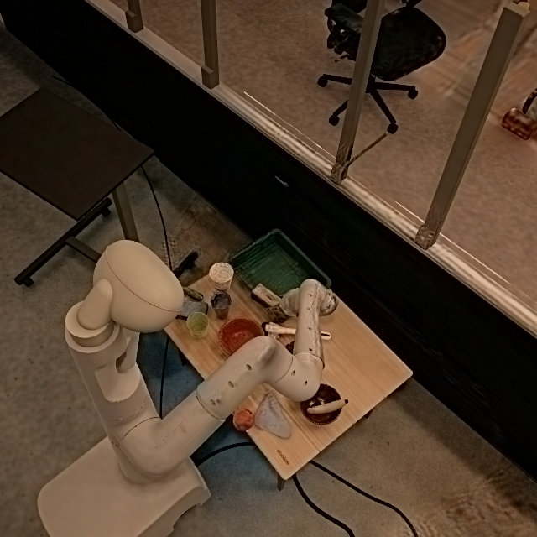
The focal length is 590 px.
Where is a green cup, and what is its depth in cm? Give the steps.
Location: (194, 325)
Opposite edges: (197, 312), (197, 339)
Apparent size = 339 − 312 = 27 px
Actual size ≈ 10.1 cm
Depth = focal length × actual size / apparent size = 590 × 10.1 / 27 = 220.7 cm
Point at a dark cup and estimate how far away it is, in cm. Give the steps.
Location: (223, 298)
Opposite edges: (221, 291), (221, 319)
Apparent size = 319 − 291 = 28 px
Actual size ≈ 10.5 cm
Depth = focal length × actual size / apparent size = 590 × 10.5 / 28 = 221.2 cm
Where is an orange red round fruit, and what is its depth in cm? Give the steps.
Location: (241, 418)
Opposite edges: (235, 412), (251, 427)
Apparent size = √((251 − 235)² + (427 − 412)²) = 22 px
Actual size ≈ 7.3 cm
Depth = focal length × actual size / apparent size = 590 × 7.3 / 22 = 195.8 cm
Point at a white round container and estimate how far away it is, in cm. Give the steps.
Location: (222, 269)
Opposite edges: (210, 277), (232, 277)
Apparent size = 232 − 210 = 22 px
Actual size ≈ 8.2 cm
Depth = focal length × actual size / apparent size = 590 × 8.2 / 22 = 219.9 cm
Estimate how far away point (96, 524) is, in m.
1.94
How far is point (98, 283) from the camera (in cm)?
120.4
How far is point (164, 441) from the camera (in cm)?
151.9
